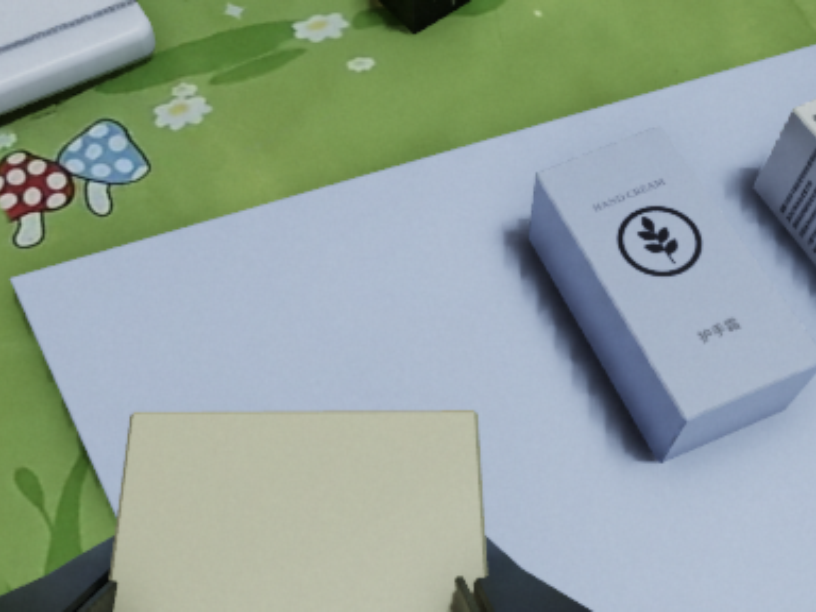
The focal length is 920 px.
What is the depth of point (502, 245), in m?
0.291
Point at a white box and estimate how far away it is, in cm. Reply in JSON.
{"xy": [630, 232], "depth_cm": 24.9}
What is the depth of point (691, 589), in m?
0.238
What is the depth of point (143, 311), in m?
0.290
